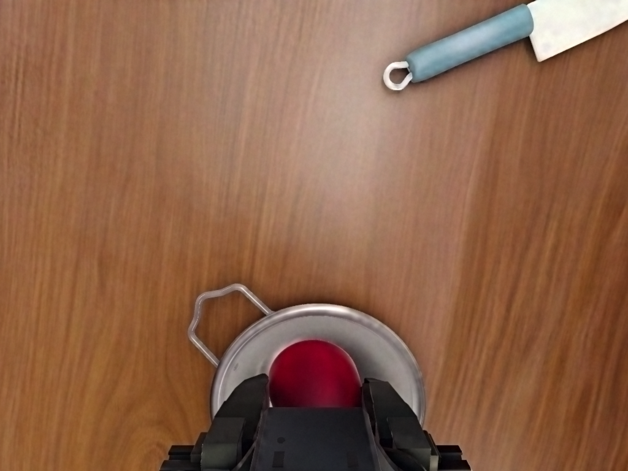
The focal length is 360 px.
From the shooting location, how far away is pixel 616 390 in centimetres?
19.7

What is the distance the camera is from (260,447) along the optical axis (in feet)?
0.27

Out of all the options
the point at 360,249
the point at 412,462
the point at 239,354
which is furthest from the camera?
the point at 360,249

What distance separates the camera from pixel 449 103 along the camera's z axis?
17.5 cm

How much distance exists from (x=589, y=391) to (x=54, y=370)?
0.29 meters

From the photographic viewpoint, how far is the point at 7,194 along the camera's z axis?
18.1cm

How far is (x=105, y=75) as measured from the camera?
173 mm

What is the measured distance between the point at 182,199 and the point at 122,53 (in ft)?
0.24

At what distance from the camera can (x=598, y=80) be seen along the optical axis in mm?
174

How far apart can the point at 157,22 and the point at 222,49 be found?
1.28 inches

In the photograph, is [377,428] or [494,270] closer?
[377,428]

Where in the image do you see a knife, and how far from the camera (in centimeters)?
[550, 16], 16.5 centimeters

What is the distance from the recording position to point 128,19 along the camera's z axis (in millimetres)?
170

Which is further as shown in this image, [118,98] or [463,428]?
[463,428]

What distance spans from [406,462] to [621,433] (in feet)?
0.59

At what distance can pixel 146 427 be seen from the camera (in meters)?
0.20

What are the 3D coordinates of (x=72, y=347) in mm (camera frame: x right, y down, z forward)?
(-129, 60, 193)

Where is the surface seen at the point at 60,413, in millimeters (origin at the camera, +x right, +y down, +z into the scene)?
(-139, 98, 198)
